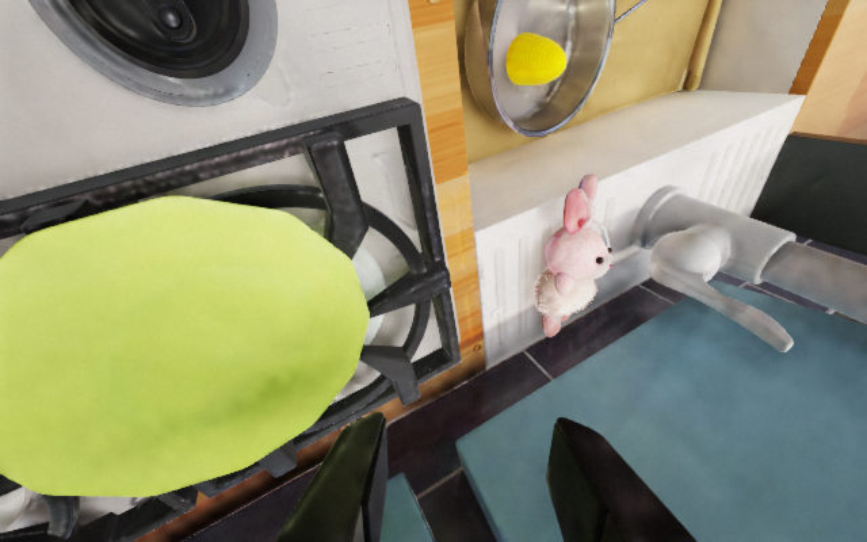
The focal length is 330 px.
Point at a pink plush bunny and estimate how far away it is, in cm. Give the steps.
Pixel: (568, 287)
Edges: (545, 244), (606, 271)
Size in the image = √((606 − 545)² + (271 − 244)²) = 67 px
Real size ≈ 3.6 cm
Distance = focal length × real size / size in the image = 330 × 3.6 / 67 = 17.7 cm
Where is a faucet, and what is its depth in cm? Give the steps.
Pixel: (836, 277)
Edges: (812, 300), (832, 254)
Size in the image = √((832 − 812)² + (300 − 254)²) = 50 px
Real size ≈ 2.5 cm
Distance = focal length × real size / size in the image = 330 × 2.5 / 50 = 16.5 cm
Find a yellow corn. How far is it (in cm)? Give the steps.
Pixel: (541, 56)
Edges: (506, 58), (565, 58)
Size in the image = 565 − 506 = 59 px
Real size ≈ 4.0 cm
Distance = focal length × real size / size in the image = 330 × 4.0 / 59 = 22.4 cm
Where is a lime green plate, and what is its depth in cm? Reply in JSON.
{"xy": [260, 335], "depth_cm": 10.7}
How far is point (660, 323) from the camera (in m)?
0.214
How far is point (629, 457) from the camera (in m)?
0.150
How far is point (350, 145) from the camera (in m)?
0.114
